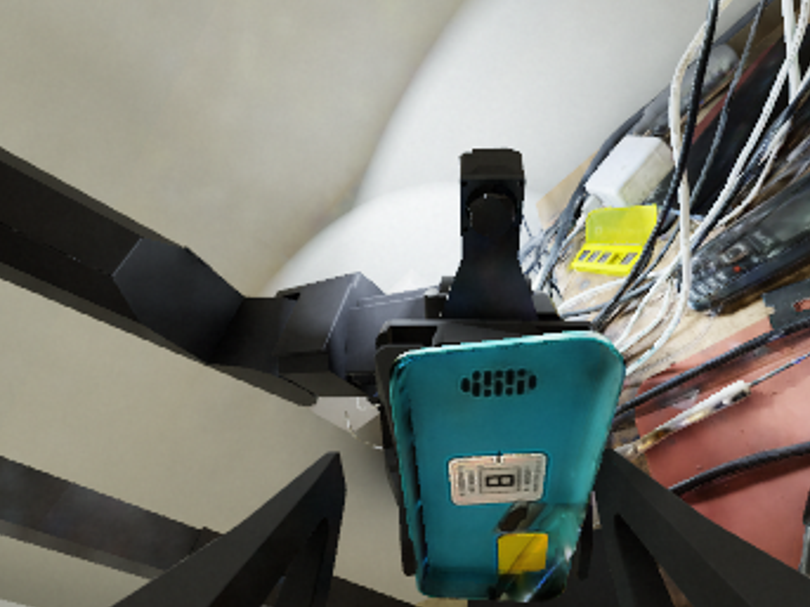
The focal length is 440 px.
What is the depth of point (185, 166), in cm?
55.9
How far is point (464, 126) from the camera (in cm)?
52.3
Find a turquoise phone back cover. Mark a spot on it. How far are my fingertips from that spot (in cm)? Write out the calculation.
Where the fingertips would meet: pixel (469, 473), depth ≈ 10.9 cm
Turquoise phone back cover: pixel (490, 499), depth ≈ 12.6 cm
Ahead = object depth − fingertip depth = 12.6 − 10.9 = 1.7 cm
Right of the fingertips ≈ 0.6 cm
Down from the fingertips ≈ 1.4 cm
Straight-line distance = √(ahead² + right² + down²) = √(1.7² + 0.6² + 1.4²) = 2.3 cm
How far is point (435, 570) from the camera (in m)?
0.149
